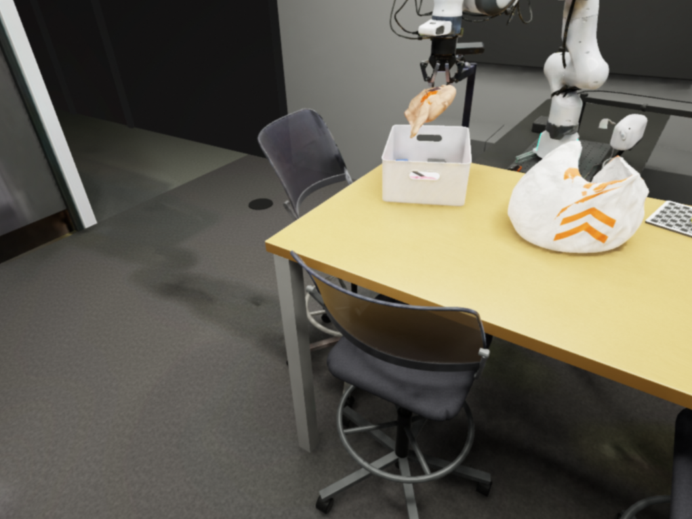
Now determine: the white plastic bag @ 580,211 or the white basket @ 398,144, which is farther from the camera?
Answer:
the white basket
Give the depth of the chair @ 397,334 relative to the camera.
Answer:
3.5 ft
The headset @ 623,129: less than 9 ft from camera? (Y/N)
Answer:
Y
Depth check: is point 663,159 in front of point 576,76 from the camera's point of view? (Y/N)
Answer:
N
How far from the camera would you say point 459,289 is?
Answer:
3.7 ft
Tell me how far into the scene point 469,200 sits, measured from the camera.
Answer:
5.1 ft
